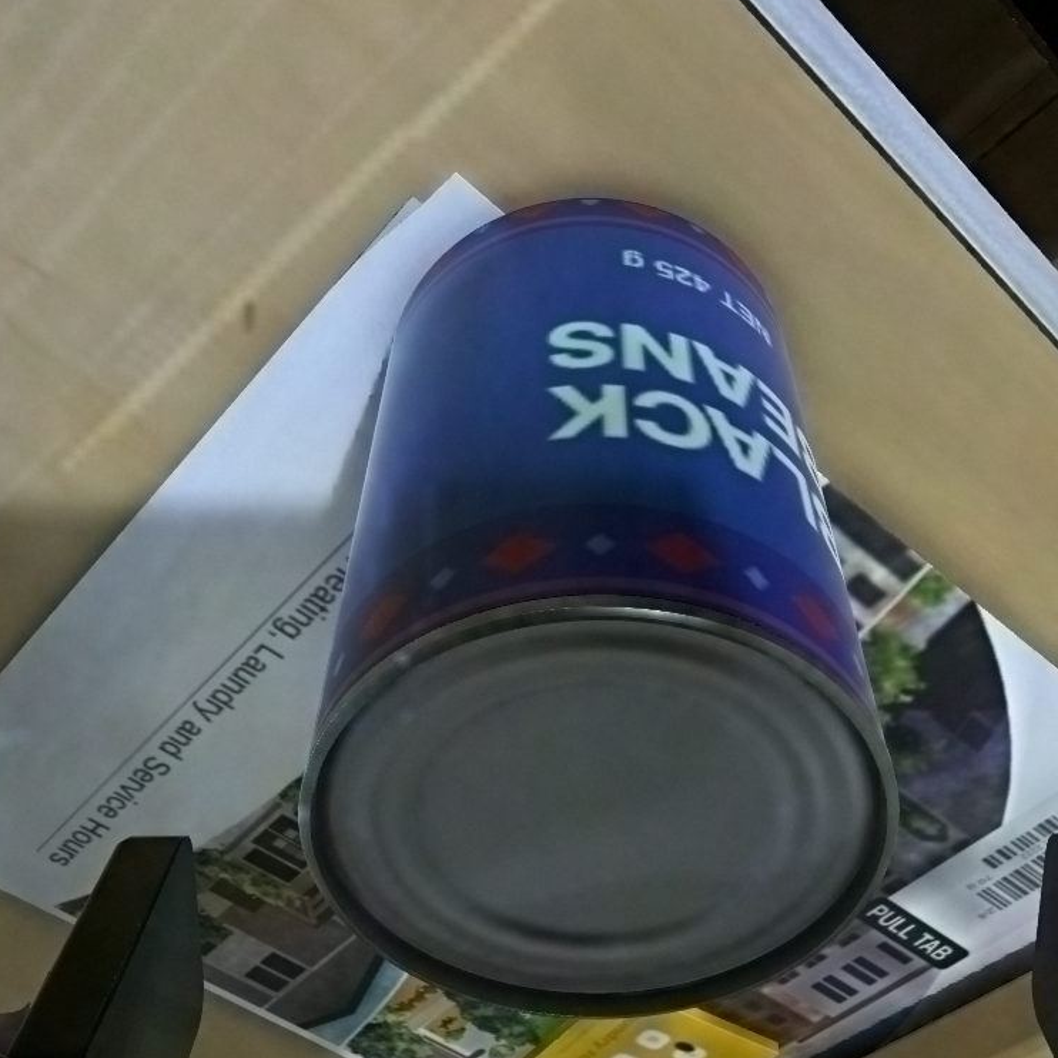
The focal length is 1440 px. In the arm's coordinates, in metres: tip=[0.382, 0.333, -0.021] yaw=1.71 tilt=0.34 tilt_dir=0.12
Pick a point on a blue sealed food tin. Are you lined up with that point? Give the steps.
Blue sealed food tin: pixel (518, 686)
Spot straight below the gripper: (609, 749)
Offset right in the image ≈ -0.011 m
Offset up in the image ≈ 0.011 m
Image right, in the arm's axes = (cos(yaw), sin(yaw)) = (cos(1.71), sin(1.71)) = (-0.139, 0.990)
Image up, in the arm's axes = (-sin(yaw), cos(yaw)) = (-0.990, -0.139)
Move = offset right × image right + offset up × image up = -0.011 × (-0.139, 0.990) + 0.011 × (-0.990, -0.139) = (-0.009, -0.012) m
Target = tip + move = (0.382, 0.333) + (-0.009, -0.012) = (0.373, 0.321) m
Length of the move = √((-0.009)² + (-0.012)²) = 0.015 m
Lined up (within 0.02 m)? 0.015 < 0.02, so yes
